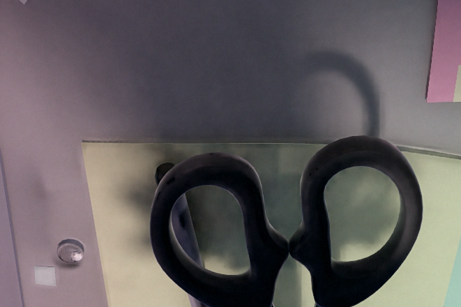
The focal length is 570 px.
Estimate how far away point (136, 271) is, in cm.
20.0
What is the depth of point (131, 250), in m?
0.195
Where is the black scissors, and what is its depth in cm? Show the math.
Pixel: (238, 301)
Edges: (153, 252), (421, 221)
Size in pixels = √((421 − 153)² + (252 − 221)²) = 270 px
Real size ≈ 6.7 cm
Distance = focal length × real size ÷ size in pixels = 570 × 6.7 ÷ 270 = 14.1 cm
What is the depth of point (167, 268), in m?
0.146
